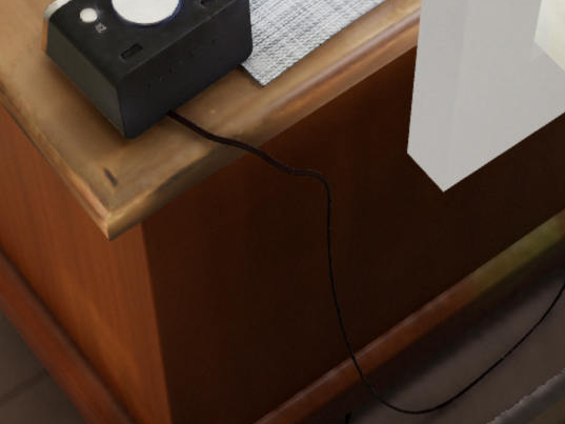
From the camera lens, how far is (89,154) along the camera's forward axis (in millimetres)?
1082

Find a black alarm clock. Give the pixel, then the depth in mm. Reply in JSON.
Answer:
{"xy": [107, 43], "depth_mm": 1044}

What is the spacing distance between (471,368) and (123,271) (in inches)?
20.30

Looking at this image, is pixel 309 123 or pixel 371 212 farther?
pixel 371 212

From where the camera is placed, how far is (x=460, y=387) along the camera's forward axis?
1.704 m

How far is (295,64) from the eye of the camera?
111.4cm

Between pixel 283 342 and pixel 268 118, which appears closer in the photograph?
pixel 268 118

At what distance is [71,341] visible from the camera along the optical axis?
1.605 metres

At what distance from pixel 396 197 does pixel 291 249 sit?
104 mm

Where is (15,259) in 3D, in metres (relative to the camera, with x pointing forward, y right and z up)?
(1.631, -0.238, -0.042)

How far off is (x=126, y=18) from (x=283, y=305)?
42.6 cm

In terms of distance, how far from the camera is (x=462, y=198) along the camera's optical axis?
4.910ft

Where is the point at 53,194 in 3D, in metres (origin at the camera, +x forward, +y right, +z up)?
(1.354, -0.170, 0.013)

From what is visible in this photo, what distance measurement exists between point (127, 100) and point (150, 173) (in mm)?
49

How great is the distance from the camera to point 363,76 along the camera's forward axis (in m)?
1.135

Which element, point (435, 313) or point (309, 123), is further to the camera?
point (435, 313)

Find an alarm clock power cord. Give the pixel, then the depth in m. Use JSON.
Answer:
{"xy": [287, 168], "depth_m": 1.108}

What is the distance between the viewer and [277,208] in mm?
1291

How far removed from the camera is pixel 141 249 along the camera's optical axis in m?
1.219
